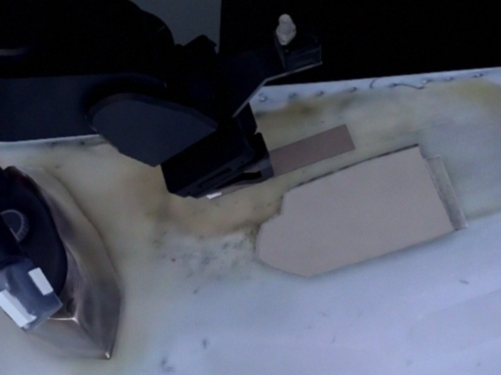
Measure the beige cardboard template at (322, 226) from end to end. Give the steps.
Real size ≈ 14.9 cm
Opposite edges: (259, 248), (435, 188)
Apparent size = √((435 - 259)² + (248 - 188)²) = 186 px
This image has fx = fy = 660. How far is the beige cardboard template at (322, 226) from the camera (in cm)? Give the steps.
Distance = focal length × real size / apparent size = 660 × 14.9 / 186 = 52.9 cm
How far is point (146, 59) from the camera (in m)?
0.37
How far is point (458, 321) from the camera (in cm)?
48.7
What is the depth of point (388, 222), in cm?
51.9
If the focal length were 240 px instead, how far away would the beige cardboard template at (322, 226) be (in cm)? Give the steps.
Distance = focal length × real size / apparent size = 240 × 14.9 / 186 = 19.2 cm
